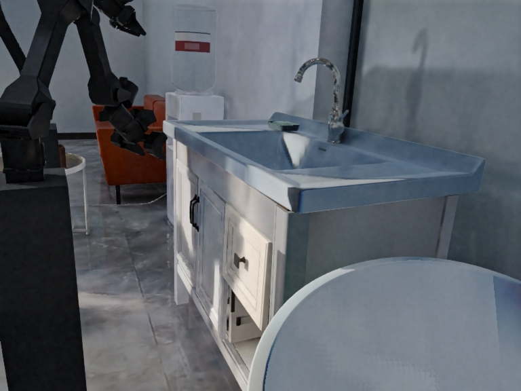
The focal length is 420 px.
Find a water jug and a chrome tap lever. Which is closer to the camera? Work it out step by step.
Water jug: pixel (193, 53), depth ≈ 235.2 cm
Chrome tap lever: pixel (338, 125), depth ≈ 130.4 cm
Compare the depths: 130.4 < 235.2
Closer: chrome tap lever
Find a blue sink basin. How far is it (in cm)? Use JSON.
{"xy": [281, 173], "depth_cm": 93.6}
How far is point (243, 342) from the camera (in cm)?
127.4
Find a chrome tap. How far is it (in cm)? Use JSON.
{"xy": [336, 116], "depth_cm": 134.8}
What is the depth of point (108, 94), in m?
1.016
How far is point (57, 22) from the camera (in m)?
0.808
